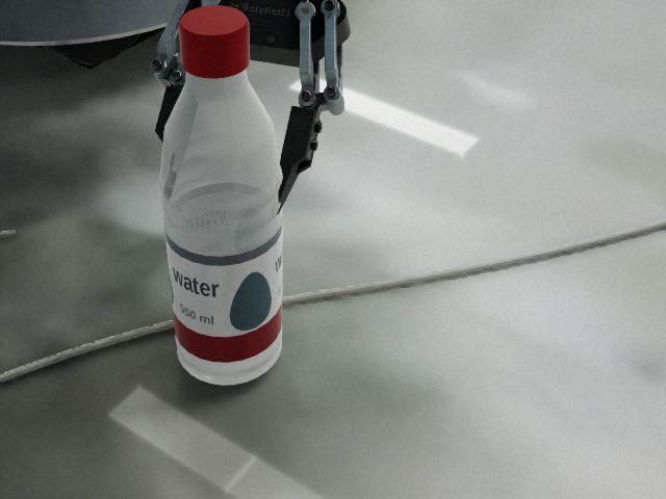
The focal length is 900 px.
[INFO] far object the grey cable near column 536, row 255 vs the water bottle near column 228, row 267: The grey cable.
[INFO] distance camera to pixel column 224, row 271: 47 centimetres.
[INFO] pixel column 173, row 64 observed depth: 50 centimetres.
[INFO] range to pixel column 190, row 0: 49 centimetres.
[INFO] range to pixel column 125, row 2: 71 centimetres.
